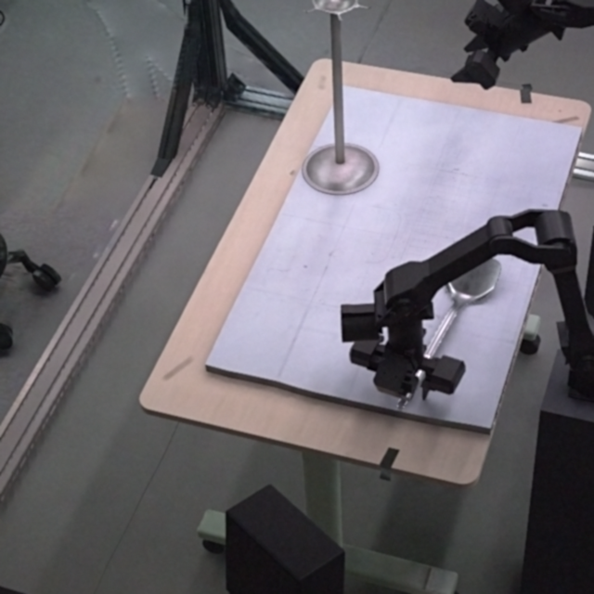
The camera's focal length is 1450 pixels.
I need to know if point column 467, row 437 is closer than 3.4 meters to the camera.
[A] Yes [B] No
A
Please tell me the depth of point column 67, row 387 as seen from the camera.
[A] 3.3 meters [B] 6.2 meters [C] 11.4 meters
A
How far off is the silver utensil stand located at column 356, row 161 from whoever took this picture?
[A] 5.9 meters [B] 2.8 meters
B
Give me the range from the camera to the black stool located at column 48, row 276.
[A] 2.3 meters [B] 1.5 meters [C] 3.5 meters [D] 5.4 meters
C
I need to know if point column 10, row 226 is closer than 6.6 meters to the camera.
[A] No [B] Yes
B
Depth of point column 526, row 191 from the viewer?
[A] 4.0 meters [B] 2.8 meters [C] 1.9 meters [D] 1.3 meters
B
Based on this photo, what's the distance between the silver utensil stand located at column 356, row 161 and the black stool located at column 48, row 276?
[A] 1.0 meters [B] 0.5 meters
A
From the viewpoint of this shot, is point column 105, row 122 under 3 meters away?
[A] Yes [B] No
B
